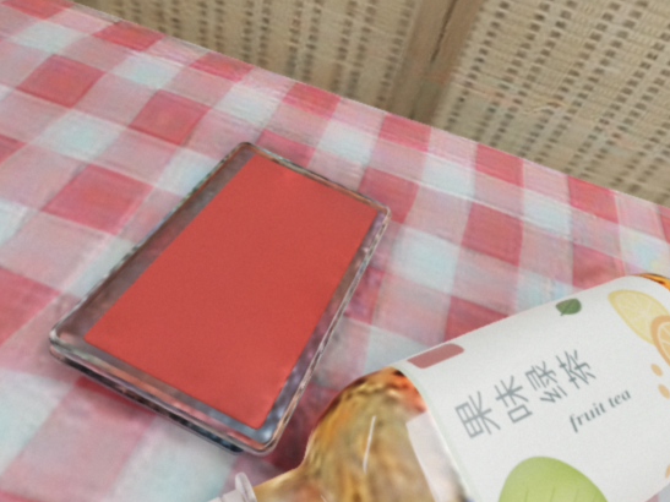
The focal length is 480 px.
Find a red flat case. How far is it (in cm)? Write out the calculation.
Position in the image: (213, 271)
Opposite edges: (151, 411), (281, 156)
Size in the image = sqrt((281 - 151)**2 + (411 - 156)**2) = 286 px
Real size ~ 12.2 cm
Distance from the camera = focal length * real size / size in the image = 480 * 12.2 / 286 = 20.5 cm
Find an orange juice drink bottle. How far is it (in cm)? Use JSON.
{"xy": [594, 435], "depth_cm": 12.7}
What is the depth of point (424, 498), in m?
0.109
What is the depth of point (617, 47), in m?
0.503
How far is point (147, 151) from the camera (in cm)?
23.8
